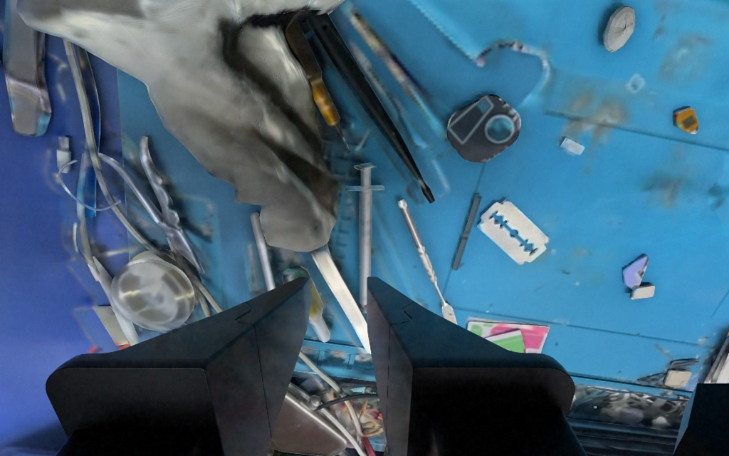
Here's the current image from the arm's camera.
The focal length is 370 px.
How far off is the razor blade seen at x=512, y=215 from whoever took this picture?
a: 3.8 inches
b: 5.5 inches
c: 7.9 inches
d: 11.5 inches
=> c
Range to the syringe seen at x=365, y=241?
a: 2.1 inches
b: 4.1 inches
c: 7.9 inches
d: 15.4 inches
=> c
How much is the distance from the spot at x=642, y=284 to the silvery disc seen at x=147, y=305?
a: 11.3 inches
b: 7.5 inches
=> a
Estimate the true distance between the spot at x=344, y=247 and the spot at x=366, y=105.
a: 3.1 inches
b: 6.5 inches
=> a
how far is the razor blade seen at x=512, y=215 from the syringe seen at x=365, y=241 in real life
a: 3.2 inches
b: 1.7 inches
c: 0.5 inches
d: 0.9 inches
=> a
